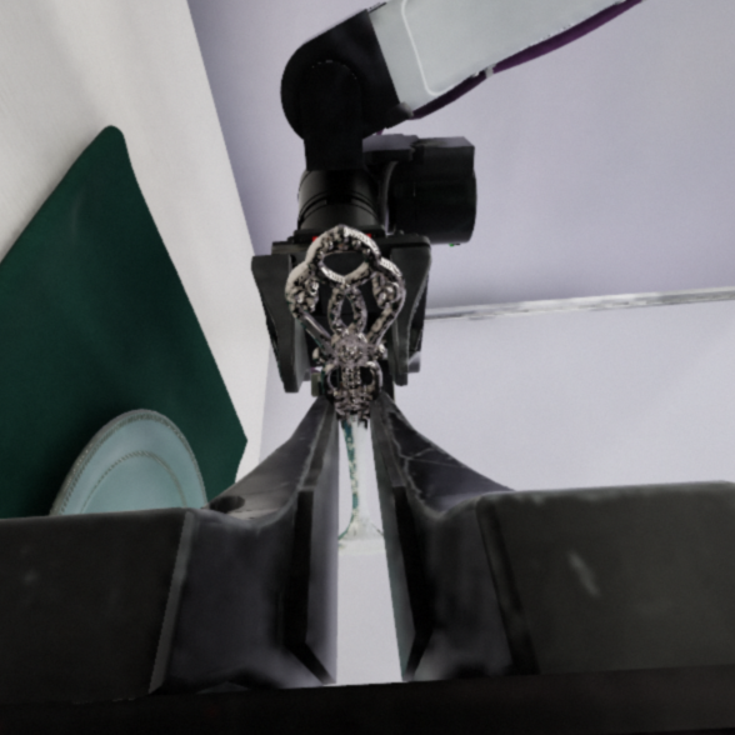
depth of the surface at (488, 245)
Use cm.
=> The camera is 83.6cm from the surface at (488, 245).
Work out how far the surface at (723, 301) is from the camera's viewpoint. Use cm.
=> The surface at (723, 301) sits about 93.5cm away.
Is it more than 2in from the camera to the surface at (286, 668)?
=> Yes
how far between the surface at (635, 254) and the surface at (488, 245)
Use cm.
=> That's roughly 26.7cm.
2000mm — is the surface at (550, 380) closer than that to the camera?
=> Yes
